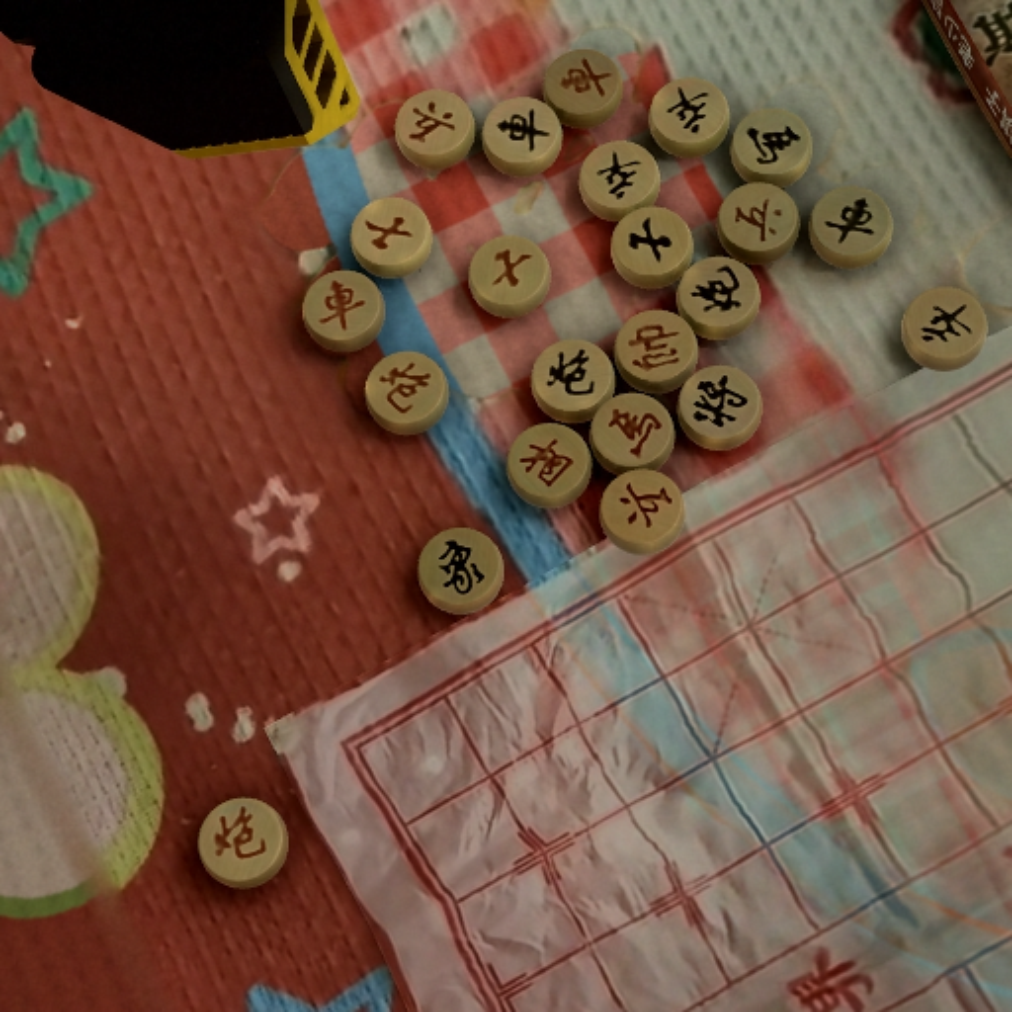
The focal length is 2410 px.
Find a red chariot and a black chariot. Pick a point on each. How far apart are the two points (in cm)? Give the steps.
Red chariot: pixel (354, 309), depth ≈ 77.3 cm
Black chariot: pixel (518, 131), depth ≈ 79.2 cm
Gap across the image ≈ 8.0 cm
Depth gap = 79.2 - 77.3 = 1.9 cm
Straight-line distance = √(gap across the image² + depth gap²) = √(8.0² + 1.9²) = 8.2 cm
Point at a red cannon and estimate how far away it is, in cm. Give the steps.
Pixel: (238, 825)
Edge pixels: (197, 843), (288, 843)
Apparent span = 288 - 197 = 91 px
Physical span ≈ 2.7 cm
Depth = focal length · physical span / apparent span = 2410 · 2.7 / 91 = 71.5 cm
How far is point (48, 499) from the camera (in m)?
0.769
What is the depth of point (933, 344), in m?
0.749
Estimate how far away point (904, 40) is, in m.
0.804
